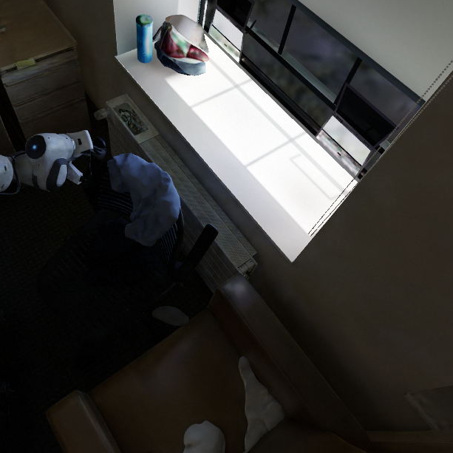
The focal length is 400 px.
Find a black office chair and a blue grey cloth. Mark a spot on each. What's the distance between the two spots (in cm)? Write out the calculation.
Black office chair: at (165, 247), depth ≈ 152.6 cm
Blue grey cloth: at (152, 192), depth ≈ 142.3 cm
Gap in the image plane ≈ 21.5 cm
Depth gap = 152.6 − 142.3 = 10.3 cm
Straight-line distance = √(gap in the image plane² + depth gap²) = √(21.5² + 10.3²) = 23.8 cm
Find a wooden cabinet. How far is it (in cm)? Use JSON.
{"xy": [52, 86], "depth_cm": 207.9}
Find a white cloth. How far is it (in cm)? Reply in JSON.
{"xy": [265, 417], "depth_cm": 145.4}
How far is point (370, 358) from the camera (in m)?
1.36
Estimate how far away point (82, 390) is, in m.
1.84
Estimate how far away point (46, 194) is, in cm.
233.5
